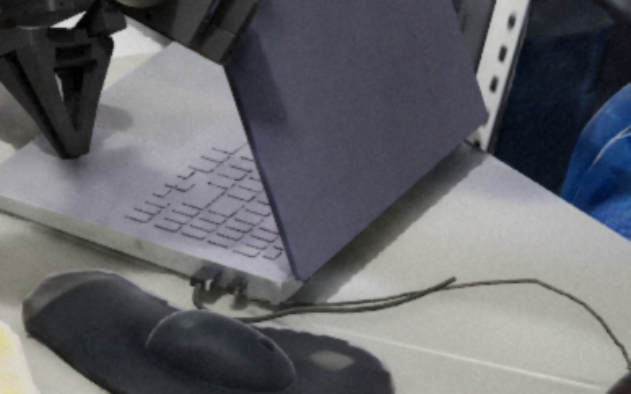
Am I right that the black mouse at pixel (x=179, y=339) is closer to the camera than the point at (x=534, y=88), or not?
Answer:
yes
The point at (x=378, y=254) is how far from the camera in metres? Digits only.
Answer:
2.85
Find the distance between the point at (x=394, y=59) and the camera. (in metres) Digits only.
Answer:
2.90
